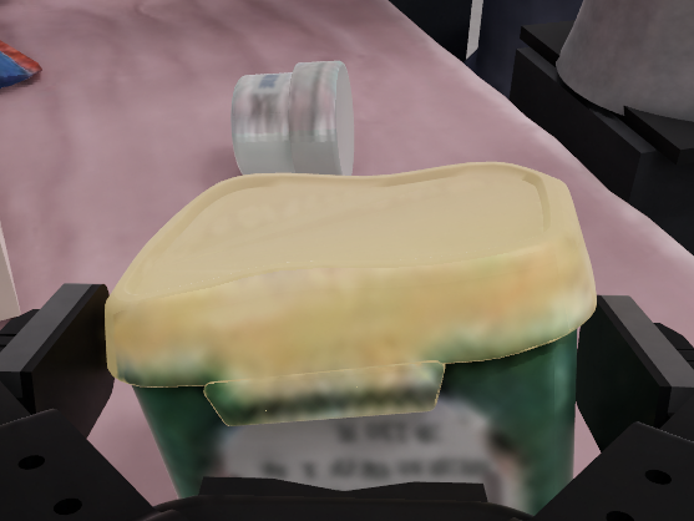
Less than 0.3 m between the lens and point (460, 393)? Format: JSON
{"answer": true}

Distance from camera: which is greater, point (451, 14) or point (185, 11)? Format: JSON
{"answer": "point (451, 14)"}

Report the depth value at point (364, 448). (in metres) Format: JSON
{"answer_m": 0.135}

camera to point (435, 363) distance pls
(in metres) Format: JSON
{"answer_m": 0.124}

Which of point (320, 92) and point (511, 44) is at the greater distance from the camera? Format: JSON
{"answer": "point (511, 44)"}

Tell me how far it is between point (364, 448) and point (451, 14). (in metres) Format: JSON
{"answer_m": 0.822}

